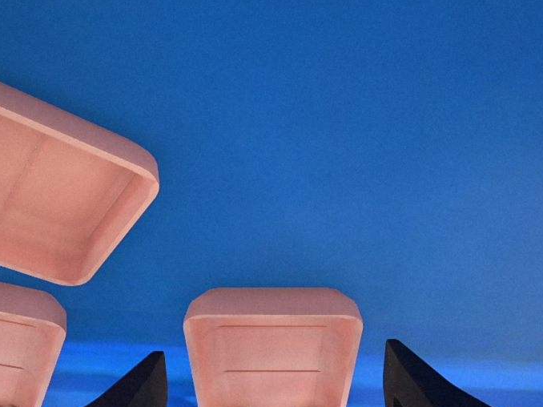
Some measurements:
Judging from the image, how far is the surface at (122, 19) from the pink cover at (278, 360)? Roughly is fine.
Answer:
4 inches.
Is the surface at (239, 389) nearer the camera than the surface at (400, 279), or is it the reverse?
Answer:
The surface at (400, 279).
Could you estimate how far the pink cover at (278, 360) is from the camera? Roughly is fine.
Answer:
7 inches.
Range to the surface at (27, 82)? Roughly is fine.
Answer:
4 inches.
